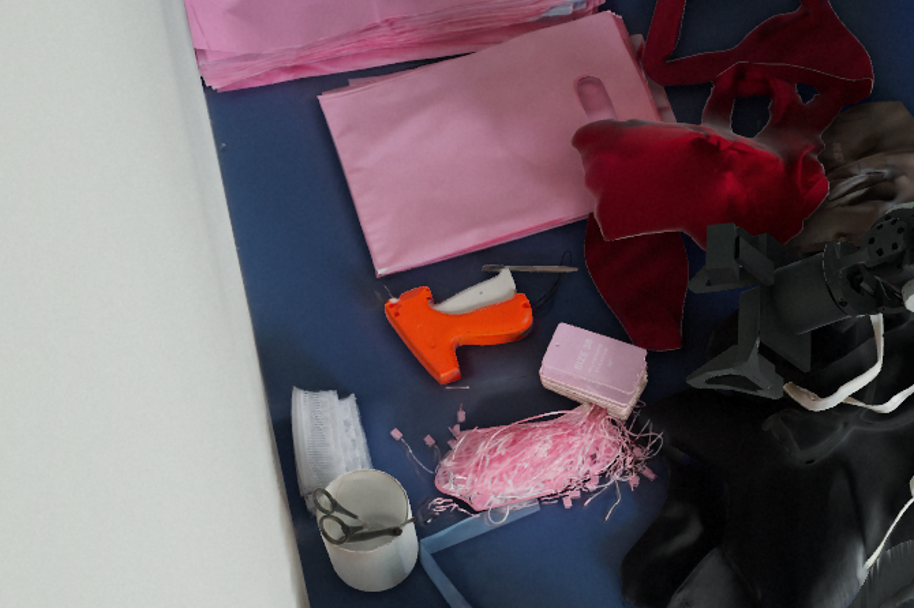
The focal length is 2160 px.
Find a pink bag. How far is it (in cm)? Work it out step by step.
Pixel: (404, 135)
Opposite edges: (348, 184), (646, 94)
Apparent size = sqrt((646 - 348)^2 + (184 - 94)^2) = 311 px
True size ≈ 30.2 cm
Distance = focal length * true size / apparent size = 2160 * 30.2 / 311 = 209.7 cm
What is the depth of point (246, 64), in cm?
212.2
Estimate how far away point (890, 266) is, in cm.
169.7
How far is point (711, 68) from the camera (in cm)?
212.2
